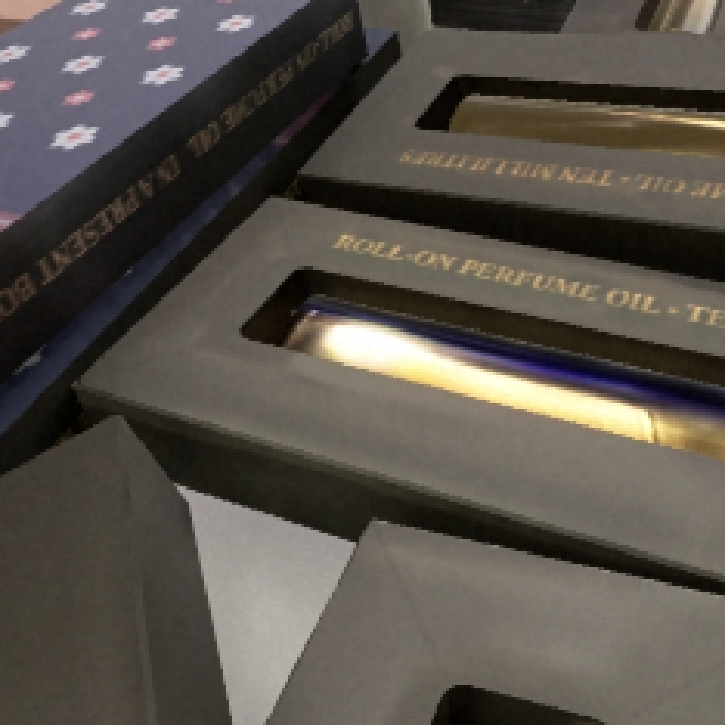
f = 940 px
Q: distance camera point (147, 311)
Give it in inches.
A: Approximately 7 inches.
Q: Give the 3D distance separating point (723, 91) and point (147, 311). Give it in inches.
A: Approximately 5 inches.
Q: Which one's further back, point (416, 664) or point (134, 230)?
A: Point (134, 230) is further.
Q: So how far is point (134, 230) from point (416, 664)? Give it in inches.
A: Roughly 4 inches.
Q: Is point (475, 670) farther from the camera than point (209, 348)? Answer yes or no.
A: No.
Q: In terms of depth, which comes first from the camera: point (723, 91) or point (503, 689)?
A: Point (503, 689) is nearer.
